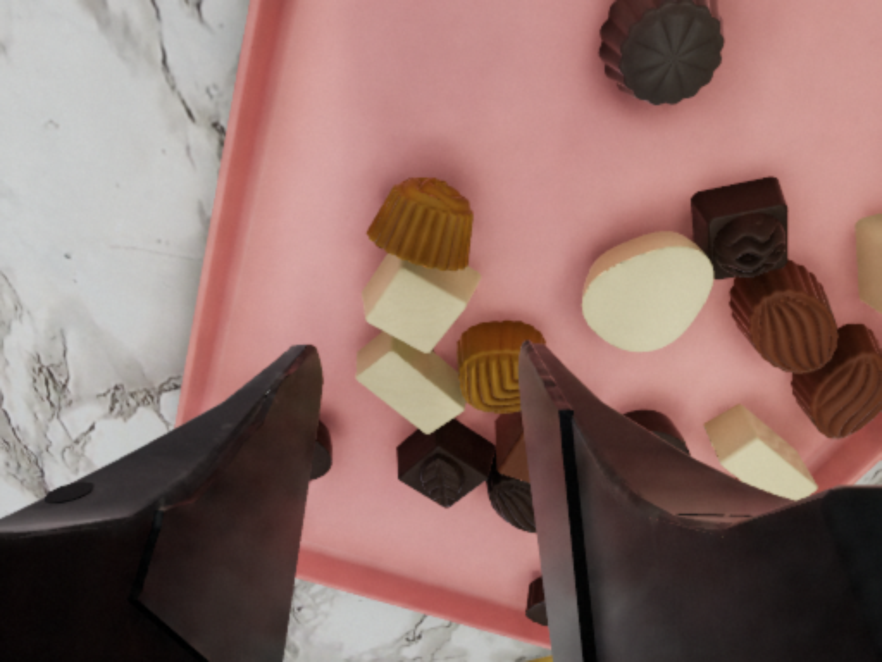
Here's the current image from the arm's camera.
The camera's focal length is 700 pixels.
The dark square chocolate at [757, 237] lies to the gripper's right.
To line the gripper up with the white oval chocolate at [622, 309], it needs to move 5.6 centimeters right.
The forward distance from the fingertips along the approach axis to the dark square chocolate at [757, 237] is 3.9 centimeters.
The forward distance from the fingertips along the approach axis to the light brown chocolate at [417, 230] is 4.3 centimeters.
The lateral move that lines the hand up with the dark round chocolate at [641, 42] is 4.9 centimeters right.
